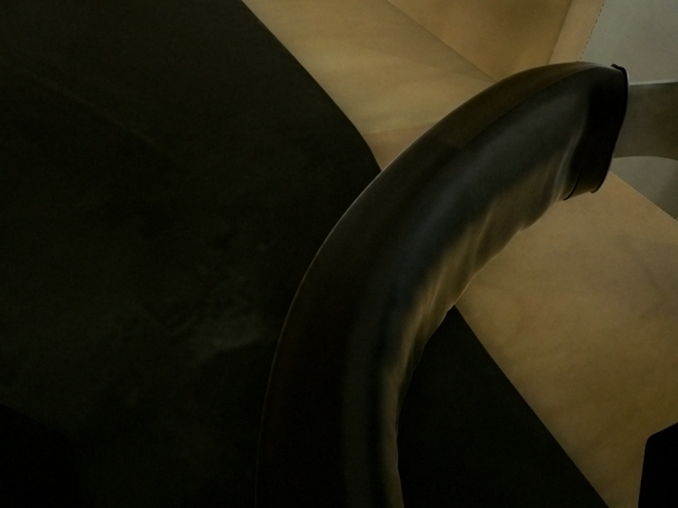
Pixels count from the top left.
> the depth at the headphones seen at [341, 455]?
3.0 in
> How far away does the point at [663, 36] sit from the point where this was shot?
23.4 in
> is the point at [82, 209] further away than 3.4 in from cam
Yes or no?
Yes
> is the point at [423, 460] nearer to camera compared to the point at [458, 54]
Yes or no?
Yes
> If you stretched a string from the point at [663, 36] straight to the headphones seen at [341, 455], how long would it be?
25.8 in
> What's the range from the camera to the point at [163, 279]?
5.7 in
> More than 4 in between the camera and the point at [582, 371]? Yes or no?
Yes
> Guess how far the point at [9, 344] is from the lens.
5.0 in
